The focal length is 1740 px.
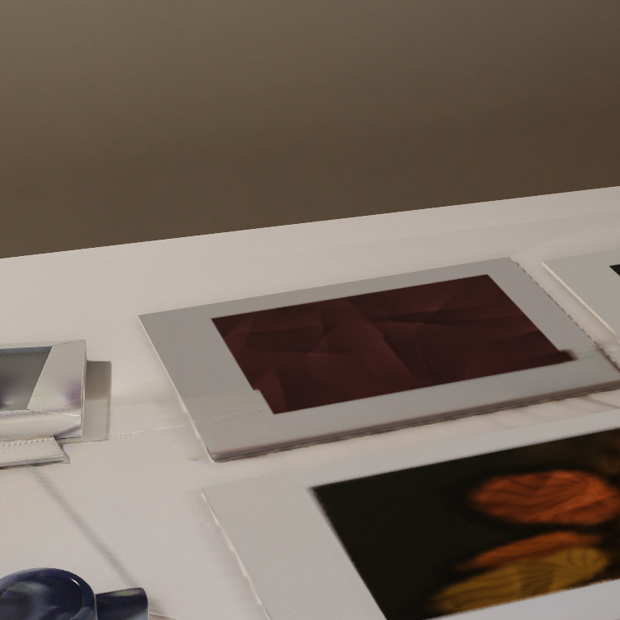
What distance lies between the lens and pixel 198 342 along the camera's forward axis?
1249 mm

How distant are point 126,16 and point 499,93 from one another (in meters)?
0.537

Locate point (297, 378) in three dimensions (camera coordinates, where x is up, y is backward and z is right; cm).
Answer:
(-4.7, -120.4, -0.9)

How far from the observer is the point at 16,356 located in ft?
3.989

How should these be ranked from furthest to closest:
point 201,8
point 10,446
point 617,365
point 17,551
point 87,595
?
point 201,8
point 617,365
point 10,446
point 17,551
point 87,595

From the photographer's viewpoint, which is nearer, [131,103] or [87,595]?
[87,595]

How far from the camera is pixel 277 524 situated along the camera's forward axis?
1.049 meters

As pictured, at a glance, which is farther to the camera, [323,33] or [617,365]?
[323,33]

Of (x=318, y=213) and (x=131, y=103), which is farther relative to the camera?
(x=318, y=213)

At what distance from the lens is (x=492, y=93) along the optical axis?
7.902 ft

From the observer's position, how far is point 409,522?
105.1cm

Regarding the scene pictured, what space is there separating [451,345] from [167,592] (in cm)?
33.5

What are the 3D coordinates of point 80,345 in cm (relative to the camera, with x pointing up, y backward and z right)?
(-2.5, -122.1, -16.1)

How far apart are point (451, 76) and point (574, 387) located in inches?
49.07

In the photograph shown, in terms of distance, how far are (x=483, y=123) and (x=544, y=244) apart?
1.048 m

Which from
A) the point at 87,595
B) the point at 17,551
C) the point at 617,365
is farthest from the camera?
the point at 617,365

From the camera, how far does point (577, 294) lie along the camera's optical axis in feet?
4.306

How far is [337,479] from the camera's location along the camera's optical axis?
1.092 metres

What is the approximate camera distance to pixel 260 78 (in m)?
2.309

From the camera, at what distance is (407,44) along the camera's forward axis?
7.682ft

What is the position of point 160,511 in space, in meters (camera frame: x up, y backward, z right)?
(-0.124, -1.070, -0.092)

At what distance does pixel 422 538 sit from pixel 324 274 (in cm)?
36.2

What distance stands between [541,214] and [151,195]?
3.236ft
